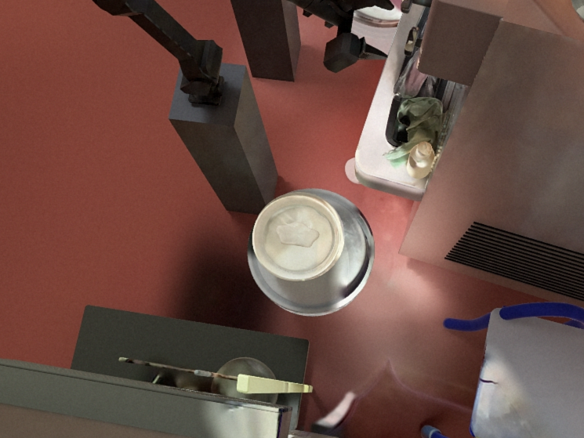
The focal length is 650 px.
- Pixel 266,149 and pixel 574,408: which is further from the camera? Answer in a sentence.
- Pixel 266,149 is farther.
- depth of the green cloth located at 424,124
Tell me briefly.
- 125 cm or so.
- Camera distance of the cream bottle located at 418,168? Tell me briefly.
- Maybe 121 cm.
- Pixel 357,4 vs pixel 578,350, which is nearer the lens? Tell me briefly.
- pixel 357,4
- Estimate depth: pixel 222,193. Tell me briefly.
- Roughly 184 cm from the viewpoint.
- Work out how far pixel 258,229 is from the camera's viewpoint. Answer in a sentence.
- It's about 147 cm away.
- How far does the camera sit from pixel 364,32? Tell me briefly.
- 186 cm, roughly.
